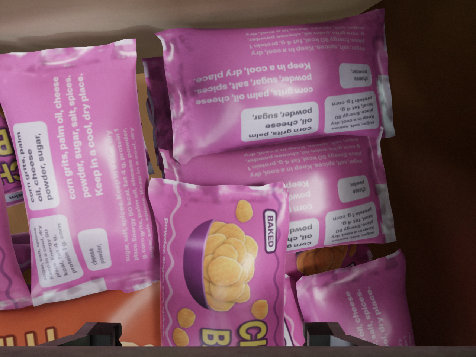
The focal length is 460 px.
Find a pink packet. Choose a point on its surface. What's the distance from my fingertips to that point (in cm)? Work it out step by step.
Where the fingertips would meet: pixel (212, 338), depth ≈ 19.9 cm
Pink packet: pixel (215, 285), depth ≈ 21.9 cm
Ahead = object depth − fingertip depth = 21.9 − 19.9 = 2.0 cm
Right of the fingertips ≈ 0.0 cm
Down from the fingertips ≈ -1.9 cm
Straight-line distance = √(ahead² + right² + down²) = √(2.0² + 0.0² + (-1.9)²) = 2.8 cm
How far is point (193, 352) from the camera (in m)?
0.14
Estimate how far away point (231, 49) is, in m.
0.24
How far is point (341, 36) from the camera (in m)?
0.25
